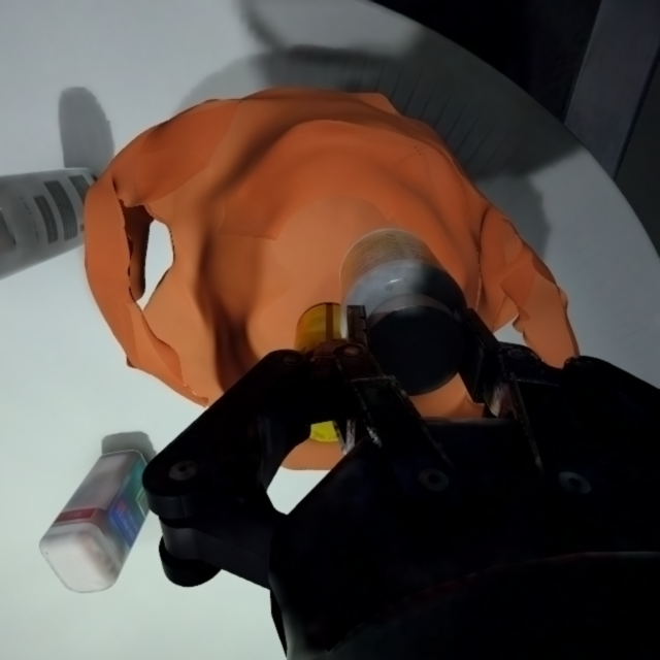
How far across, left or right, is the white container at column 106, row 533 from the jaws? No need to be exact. left: 20 cm
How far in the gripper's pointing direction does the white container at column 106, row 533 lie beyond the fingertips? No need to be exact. 5 cm
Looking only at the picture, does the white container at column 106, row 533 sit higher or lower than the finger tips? lower
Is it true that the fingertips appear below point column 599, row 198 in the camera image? yes
